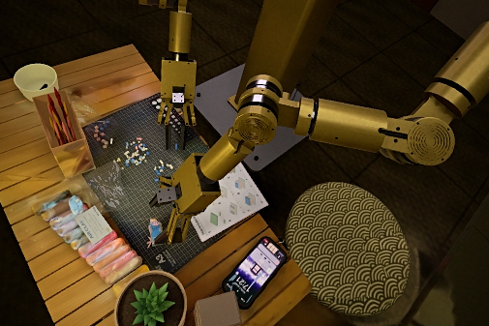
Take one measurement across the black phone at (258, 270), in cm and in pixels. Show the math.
Actual size: about 7.8 cm
Opposite edges: (244, 258), (270, 281)
Apparent size = sqrt((270 - 244)^2 + (281 - 258)^2) = 35 px
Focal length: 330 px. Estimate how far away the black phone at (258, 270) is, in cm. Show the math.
Depth = focal length * actual size / apparent size = 330 * 7.8 / 35 = 73.5 cm
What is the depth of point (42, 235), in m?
0.720
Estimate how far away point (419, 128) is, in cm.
50.4
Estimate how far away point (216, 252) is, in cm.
78.8
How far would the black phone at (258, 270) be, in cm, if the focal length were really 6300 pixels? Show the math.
Depth = focal length * actual size / apparent size = 6300 * 7.8 / 35 = 1404.0 cm
